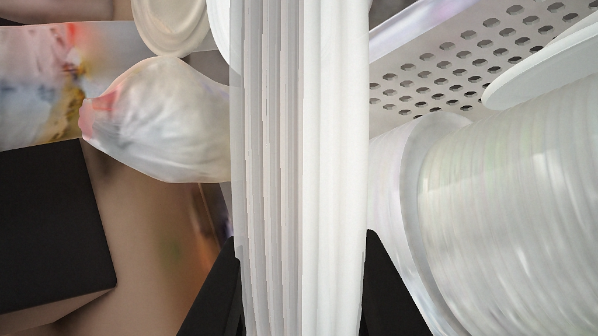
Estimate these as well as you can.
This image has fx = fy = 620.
- Find the distance between the plastic lid at (260, 195) and the camera. Measure in m. Tell me briefly.
- Approximately 0.109 m.
- Estimate depth: the spot at (481, 115). Measure in m. Tell me briefly.
- The spot at (481, 115) sits about 0.378 m away.
- In terms of distance to the camera, which is greater: the spot at (235, 296) or the spot at (570, 186)? Tell me briefly.
- The spot at (570, 186), it's more distant.
- What's the camera's distance to the spot at (364, 272)? Measure in m. Tell me briefly.
- Approximately 0.110 m.
- In the actual world, the plastic lid at (260, 195) is how far from the spot at (364, 272)? Measure in m. Tell me briefly.
- approx 0.023 m
